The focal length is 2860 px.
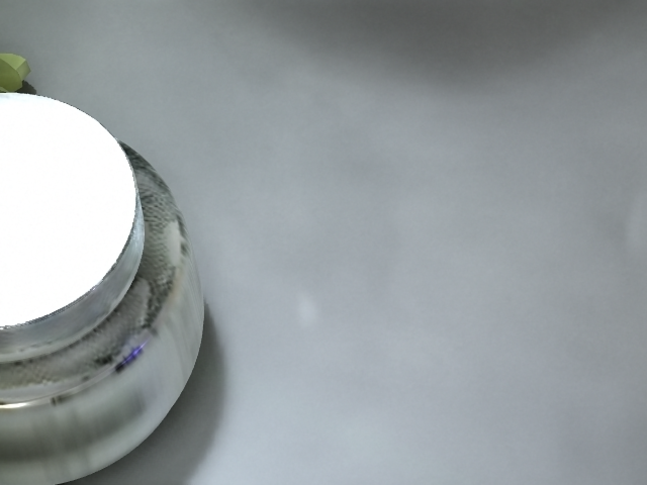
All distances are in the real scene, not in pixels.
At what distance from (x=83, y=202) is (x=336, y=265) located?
3.26 inches

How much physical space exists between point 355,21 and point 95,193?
0.122 metres

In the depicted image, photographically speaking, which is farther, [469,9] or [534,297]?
[469,9]

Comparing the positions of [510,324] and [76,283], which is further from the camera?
[510,324]

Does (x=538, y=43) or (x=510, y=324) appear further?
(x=538, y=43)

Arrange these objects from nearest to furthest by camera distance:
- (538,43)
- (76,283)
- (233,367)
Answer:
(76,283) < (233,367) < (538,43)

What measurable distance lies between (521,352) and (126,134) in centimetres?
11.5

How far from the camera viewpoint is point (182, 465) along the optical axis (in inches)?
25.75

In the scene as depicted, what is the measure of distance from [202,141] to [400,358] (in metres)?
0.079

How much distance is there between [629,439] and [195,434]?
0.099 meters

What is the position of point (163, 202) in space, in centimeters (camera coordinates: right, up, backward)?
(-3.6, 0.9, -64.2)

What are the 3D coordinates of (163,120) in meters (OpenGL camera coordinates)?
(-0.040, 0.030, -0.706)

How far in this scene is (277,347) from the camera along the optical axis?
0.670 meters

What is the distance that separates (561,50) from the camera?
0.711 meters

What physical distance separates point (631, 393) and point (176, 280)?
11.0cm

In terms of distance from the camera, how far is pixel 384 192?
69.1cm

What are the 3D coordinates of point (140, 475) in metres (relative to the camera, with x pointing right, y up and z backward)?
(-0.042, -0.053, -0.653)

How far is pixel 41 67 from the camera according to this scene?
2.352 feet

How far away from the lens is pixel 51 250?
0.615 m

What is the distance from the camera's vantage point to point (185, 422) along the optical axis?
0.660 m

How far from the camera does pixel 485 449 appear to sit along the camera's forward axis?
0.652 metres

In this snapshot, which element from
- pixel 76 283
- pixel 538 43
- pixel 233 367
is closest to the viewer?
pixel 76 283

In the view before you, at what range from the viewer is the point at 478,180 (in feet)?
2.270
